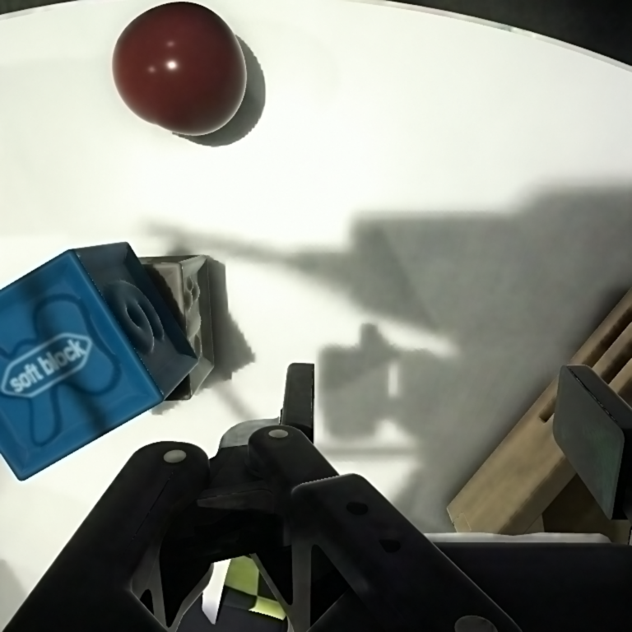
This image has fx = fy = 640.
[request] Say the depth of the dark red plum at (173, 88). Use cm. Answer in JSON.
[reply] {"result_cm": 23.4}
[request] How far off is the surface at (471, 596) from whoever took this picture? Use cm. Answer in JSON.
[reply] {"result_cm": 7.8}
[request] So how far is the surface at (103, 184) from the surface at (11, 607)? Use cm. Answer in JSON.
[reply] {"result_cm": 21.9}
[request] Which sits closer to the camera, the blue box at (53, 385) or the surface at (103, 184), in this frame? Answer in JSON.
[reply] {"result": "blue box at (53, 385)"}
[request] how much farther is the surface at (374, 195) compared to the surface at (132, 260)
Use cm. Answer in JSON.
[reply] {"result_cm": 5.2}
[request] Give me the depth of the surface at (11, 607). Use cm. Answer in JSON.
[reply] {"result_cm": 32.6}
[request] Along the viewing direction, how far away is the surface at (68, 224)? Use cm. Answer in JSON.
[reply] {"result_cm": 29.6}
